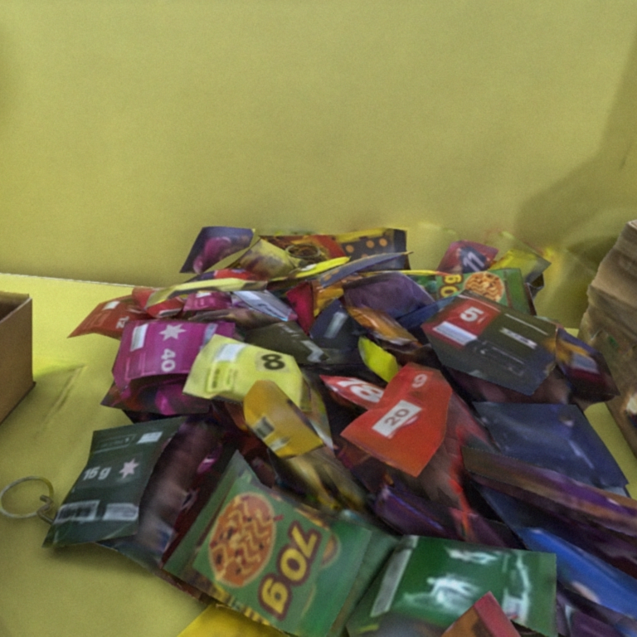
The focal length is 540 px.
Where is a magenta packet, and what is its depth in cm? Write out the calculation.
Pixel: (145, 346)
Edges: (114, 361), (234, 323)
Apparent size = √((234 − 114)² + (361 − 323)²) = 126 px
Actual size ≈ 6.5 cm
Depth = focal length × actual size / apparent size = 540 × 6.5 / 126 = 27.9 cm
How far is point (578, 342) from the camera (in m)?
0.260
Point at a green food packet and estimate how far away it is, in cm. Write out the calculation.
Pixel: (274, 556)
Edges: (201, 510), (346, 597)
Apparent size = √((346 − 201)² + (597 − 510)²) = 169 px
Actual size ≈ 5.8 cm
Depth = focal length × actual size / apparent size = 540 × 5.8 / 169 = 18.5 cm
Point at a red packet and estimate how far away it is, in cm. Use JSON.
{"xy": [422, 405], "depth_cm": 19.5}
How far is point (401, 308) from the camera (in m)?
0.294
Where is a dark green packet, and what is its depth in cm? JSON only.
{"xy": [115, 483], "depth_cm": 21.2}
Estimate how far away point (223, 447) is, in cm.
23.3
